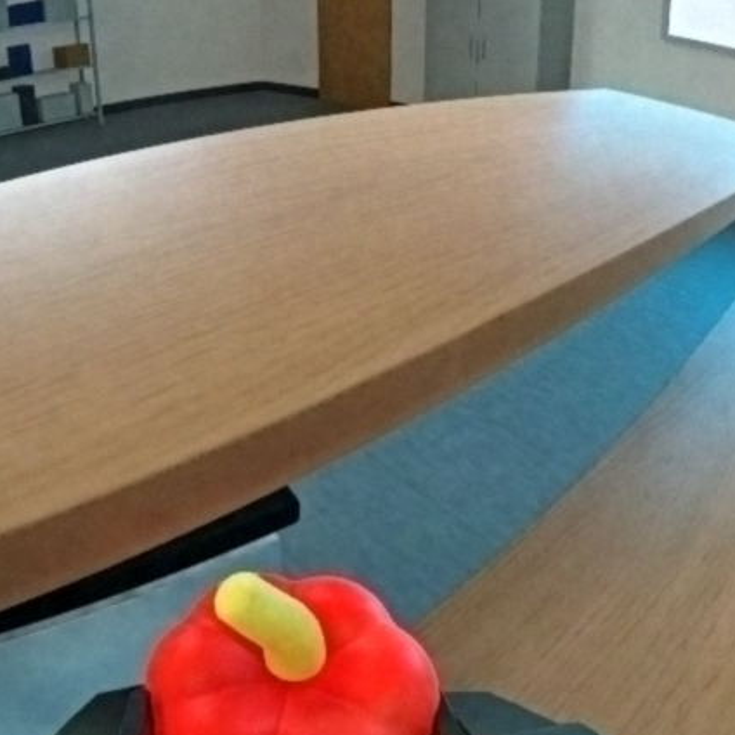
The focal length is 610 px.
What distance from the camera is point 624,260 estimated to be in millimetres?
184

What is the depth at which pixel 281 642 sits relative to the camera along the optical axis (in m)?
0.068

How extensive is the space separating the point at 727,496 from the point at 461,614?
0.139 m

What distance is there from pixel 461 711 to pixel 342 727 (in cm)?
2.0

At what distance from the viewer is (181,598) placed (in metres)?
0.401

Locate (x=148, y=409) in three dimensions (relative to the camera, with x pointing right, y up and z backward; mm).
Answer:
(-40, -8, -106)

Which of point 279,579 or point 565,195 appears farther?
point 565,195

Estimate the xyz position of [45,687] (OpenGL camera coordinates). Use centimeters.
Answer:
(-22.9, -24.8, -36.7)

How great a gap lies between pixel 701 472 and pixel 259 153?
253 millimetres

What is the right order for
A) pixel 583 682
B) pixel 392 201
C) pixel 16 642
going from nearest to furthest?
pixel 583 682
pixel 392 201
pixel 16 642

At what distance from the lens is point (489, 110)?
39.4 centimetres

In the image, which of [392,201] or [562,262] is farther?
[392,201]

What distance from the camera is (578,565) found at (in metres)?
0.209

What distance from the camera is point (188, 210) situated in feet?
0.647

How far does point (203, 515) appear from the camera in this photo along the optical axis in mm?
106

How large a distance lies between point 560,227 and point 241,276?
110 millimetres

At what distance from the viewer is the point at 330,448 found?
12.1 cm

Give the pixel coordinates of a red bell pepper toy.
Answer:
[267,659]
